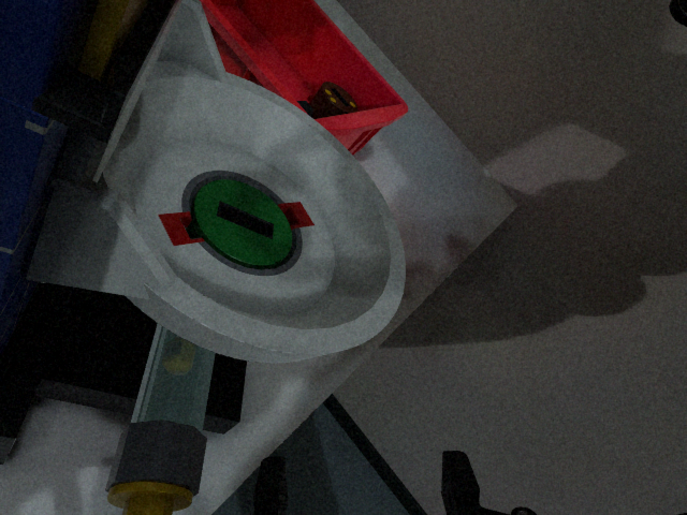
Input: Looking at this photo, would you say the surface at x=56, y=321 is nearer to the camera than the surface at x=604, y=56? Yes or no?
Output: Yes.
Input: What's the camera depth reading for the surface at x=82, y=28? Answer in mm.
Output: Roughly 74 millimetres.
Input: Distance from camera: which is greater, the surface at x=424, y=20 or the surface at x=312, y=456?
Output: The surface at x=312, y=456.
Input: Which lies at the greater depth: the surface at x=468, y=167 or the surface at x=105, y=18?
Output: The surface at x=468, y=167.
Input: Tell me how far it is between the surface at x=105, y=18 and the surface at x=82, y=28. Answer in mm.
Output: Roughly 5 millimetres.
